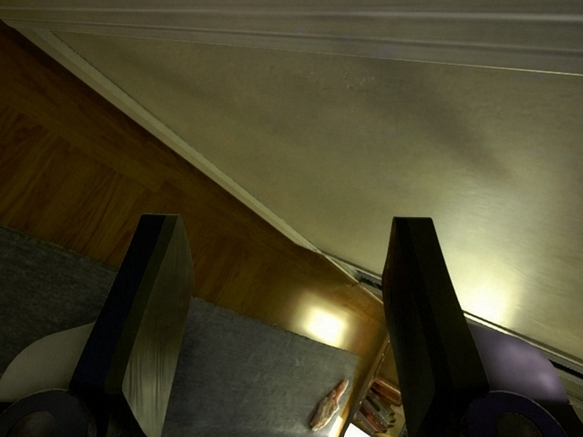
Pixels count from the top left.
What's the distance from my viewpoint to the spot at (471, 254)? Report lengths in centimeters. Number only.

81.8

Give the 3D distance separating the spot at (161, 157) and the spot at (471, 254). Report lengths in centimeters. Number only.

88.3

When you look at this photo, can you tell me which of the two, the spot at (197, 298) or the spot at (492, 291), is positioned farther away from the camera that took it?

spot at (197, 298)

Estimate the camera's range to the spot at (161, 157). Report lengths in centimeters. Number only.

123.9

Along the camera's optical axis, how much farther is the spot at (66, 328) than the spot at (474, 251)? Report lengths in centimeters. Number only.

37.0

